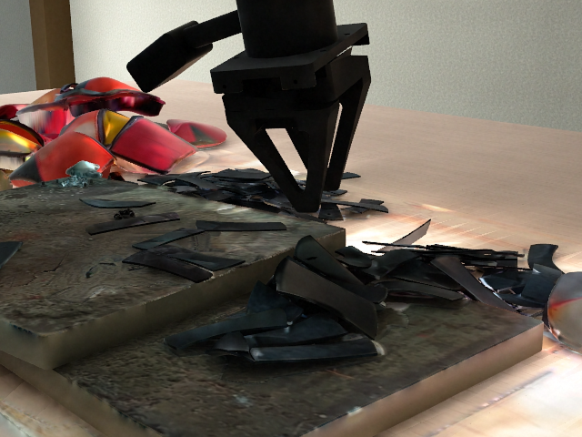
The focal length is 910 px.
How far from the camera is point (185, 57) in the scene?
56.6 cm

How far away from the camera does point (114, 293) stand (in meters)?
0.468

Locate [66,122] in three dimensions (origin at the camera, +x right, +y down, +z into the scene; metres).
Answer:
(-0.248, -0.106, 1.011)

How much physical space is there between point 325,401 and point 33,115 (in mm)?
718

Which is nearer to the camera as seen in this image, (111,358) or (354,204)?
(111,358)

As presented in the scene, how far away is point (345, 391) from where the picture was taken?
0.396 m

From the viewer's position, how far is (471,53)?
1717 mm

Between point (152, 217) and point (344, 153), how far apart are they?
0.438 feet

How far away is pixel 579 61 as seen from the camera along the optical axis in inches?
61.22

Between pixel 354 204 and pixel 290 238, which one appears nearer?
pixel 290 238

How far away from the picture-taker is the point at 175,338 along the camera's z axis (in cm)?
44.6

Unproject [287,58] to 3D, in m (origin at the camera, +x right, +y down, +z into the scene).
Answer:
(-0.002, -0.091, 0.521)

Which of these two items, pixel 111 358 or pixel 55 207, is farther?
pixel 55 207

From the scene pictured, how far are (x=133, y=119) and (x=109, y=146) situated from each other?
0.042 metres

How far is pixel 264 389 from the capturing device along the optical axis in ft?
1.307

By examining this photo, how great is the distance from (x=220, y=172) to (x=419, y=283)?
0.312 m

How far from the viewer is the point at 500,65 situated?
5.493ft
